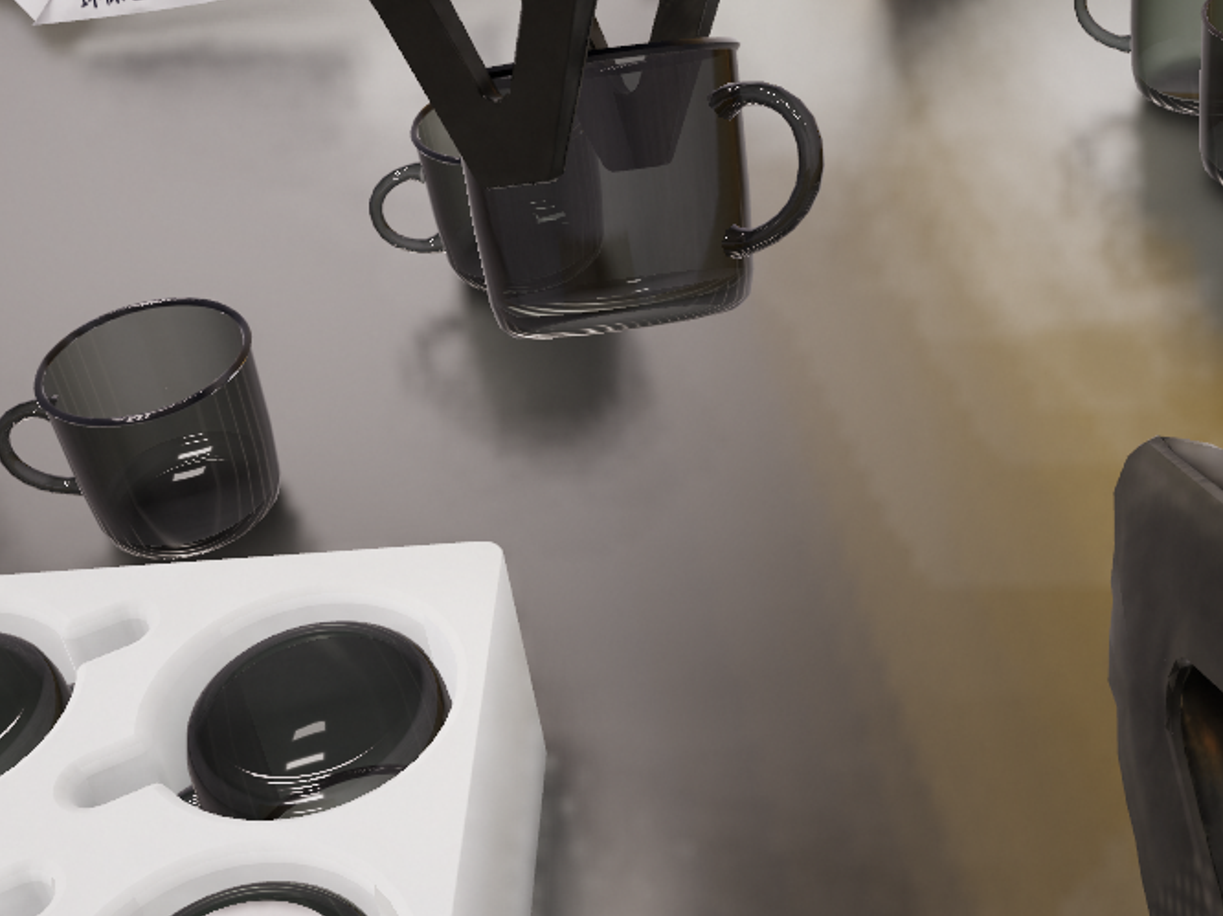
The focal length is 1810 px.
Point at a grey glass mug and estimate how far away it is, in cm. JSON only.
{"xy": [654, 109], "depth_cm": 31.0}
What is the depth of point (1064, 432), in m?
0.457
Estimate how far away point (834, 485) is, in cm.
45.3
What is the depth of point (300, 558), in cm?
36.6
